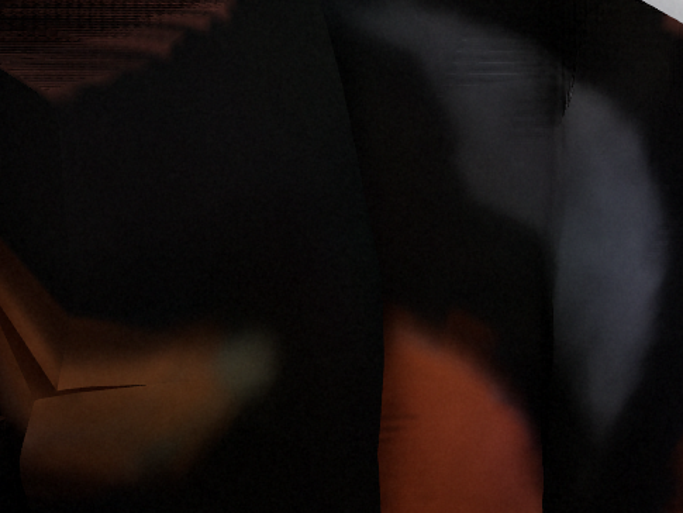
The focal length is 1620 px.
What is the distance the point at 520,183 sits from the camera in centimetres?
15.5

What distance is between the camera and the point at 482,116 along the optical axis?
158mm

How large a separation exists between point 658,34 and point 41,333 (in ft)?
0.208

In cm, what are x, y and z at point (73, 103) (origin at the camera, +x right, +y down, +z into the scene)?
(-2.2, -1.3, 13.6)

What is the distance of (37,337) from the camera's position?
14.6 cm

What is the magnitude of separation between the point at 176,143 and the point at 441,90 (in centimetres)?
3.1

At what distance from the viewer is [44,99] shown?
0.137m

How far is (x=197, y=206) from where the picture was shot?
14.3 centimetres

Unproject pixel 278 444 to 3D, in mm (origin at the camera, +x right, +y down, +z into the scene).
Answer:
(-6, 17, 151)

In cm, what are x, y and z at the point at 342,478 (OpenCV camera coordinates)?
(0.0, 2.1, 15.3)

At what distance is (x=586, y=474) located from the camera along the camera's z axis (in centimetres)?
15.6

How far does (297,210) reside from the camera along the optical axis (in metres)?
0.150

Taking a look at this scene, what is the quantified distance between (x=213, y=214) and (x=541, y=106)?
0.115 ft

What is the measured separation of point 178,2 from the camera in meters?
0.149

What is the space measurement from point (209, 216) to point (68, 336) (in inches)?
0.63

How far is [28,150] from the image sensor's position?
0.143 meters
